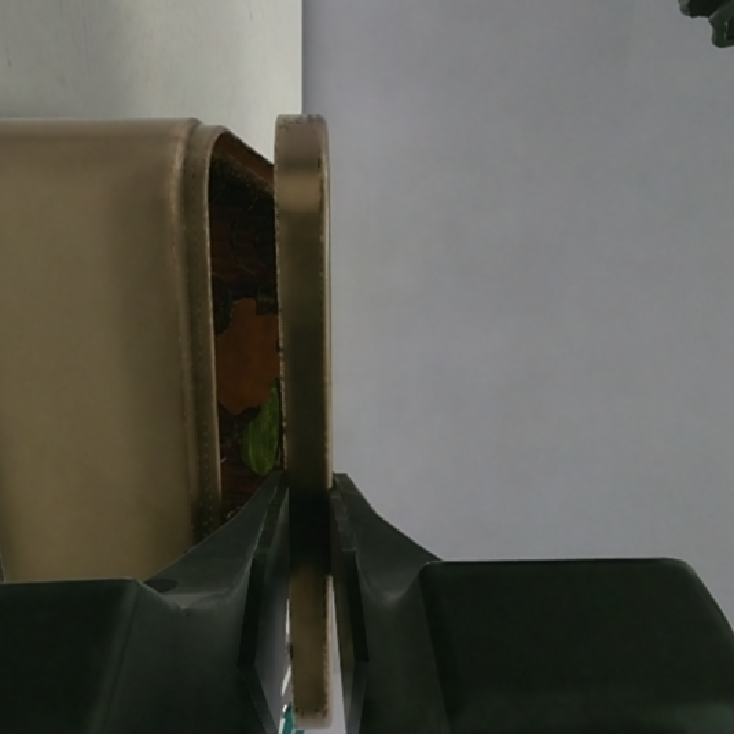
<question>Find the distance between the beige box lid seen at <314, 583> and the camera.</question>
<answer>13.8 cm</answer>
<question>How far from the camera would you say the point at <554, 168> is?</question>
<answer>69.6 cm</answer>
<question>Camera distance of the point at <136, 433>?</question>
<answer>12.2 cm</answer>
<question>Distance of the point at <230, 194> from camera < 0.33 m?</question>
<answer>yes</answer>
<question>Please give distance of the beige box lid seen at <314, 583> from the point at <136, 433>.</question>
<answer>6.2 cm</answer>
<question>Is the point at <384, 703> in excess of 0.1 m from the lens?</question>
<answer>no</answer>
